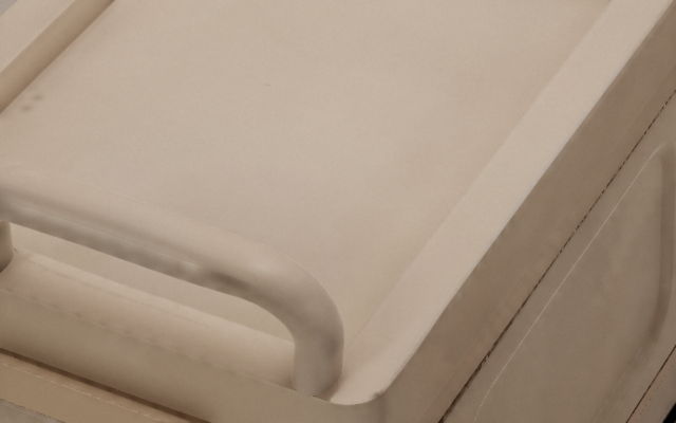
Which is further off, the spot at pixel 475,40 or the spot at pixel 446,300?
spot at pixel 475,40
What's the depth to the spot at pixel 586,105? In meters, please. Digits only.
1.042
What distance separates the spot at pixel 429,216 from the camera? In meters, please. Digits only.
1.036
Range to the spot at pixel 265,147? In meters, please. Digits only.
1.072
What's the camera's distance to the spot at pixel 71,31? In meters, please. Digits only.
1.128
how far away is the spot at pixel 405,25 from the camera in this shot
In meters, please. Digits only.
1.129
